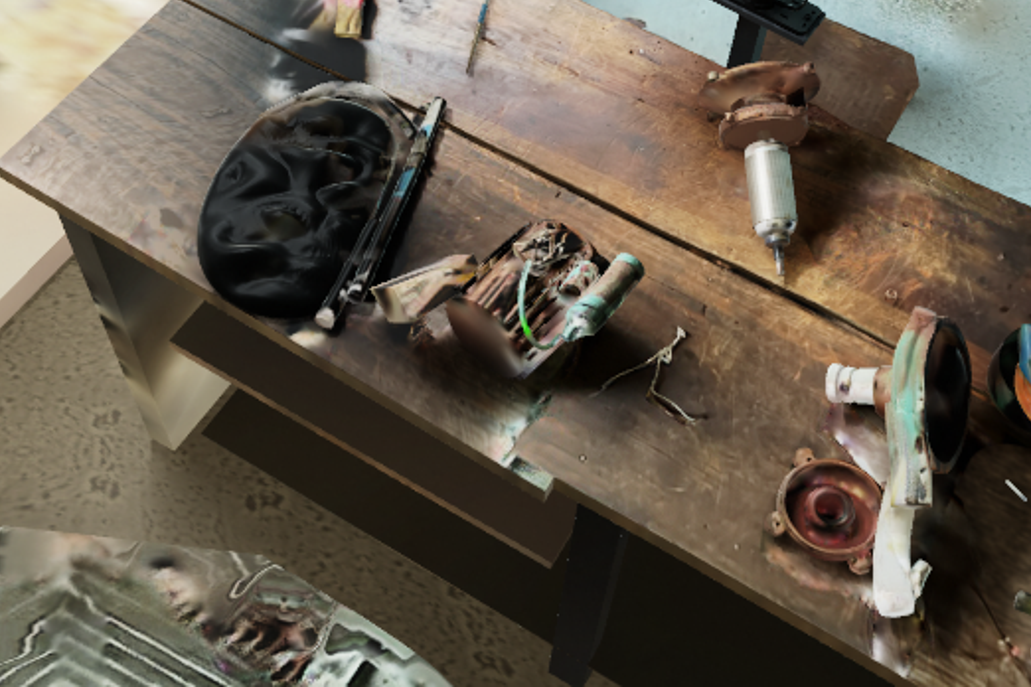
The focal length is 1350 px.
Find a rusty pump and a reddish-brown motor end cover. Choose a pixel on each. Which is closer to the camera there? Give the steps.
Rusty pump: at (767, 119), depth ~ 193.7 cm
Reddish-brown motor end cover: at (824, 520), depth ~ 168.9 cm
Compare the depths: 168.9 < 193.7
Closer to the camera: reddish-brown motor end cover
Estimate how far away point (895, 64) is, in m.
2.63
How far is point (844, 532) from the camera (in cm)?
169.7
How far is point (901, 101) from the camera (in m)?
2.58
